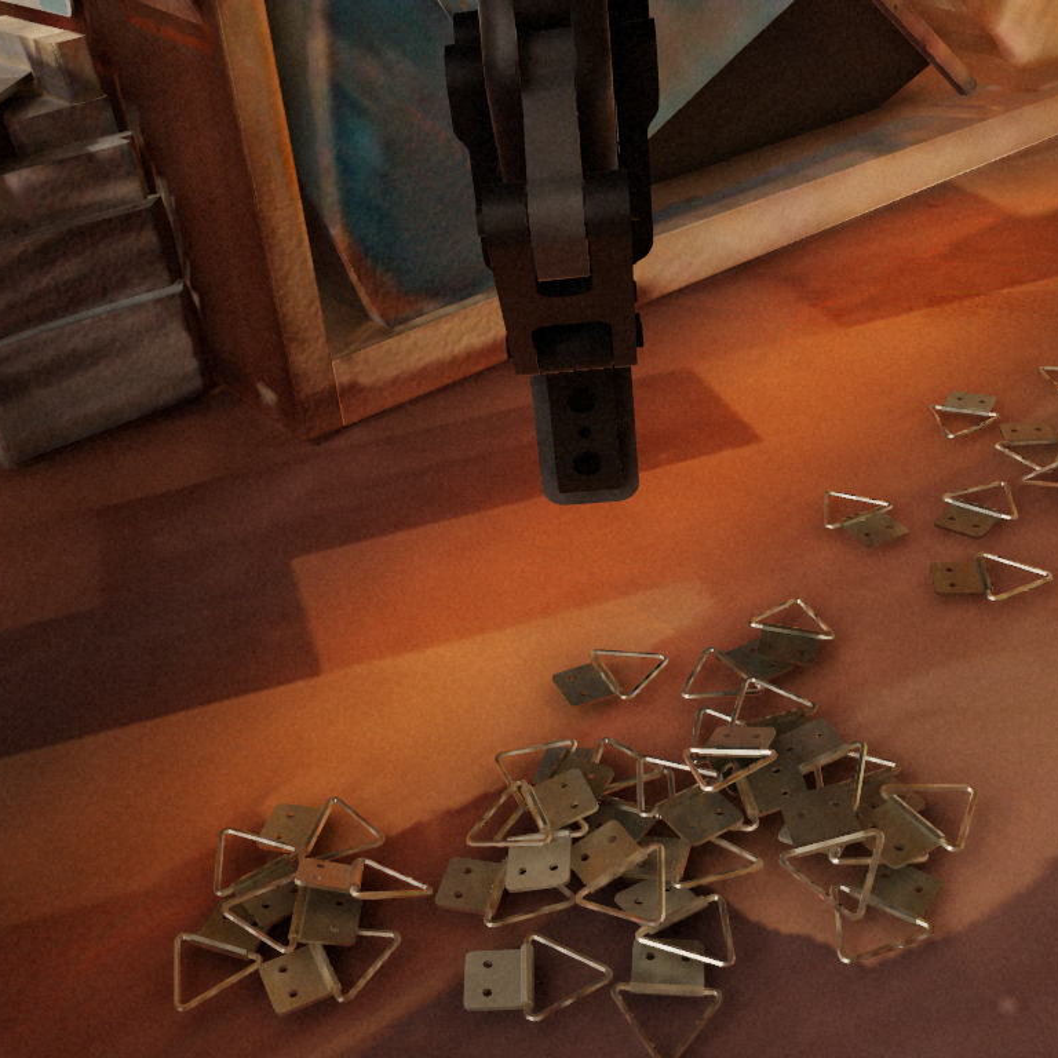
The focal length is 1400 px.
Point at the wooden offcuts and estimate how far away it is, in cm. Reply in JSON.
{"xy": [77, 236], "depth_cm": 49.2}
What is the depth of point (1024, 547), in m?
0.389
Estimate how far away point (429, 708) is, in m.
0.368
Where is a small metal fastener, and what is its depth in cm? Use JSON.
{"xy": [320, 879], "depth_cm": 30.5}
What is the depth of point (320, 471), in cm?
48.4
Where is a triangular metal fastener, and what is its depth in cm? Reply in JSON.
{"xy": [602, 683], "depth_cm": 36.1}
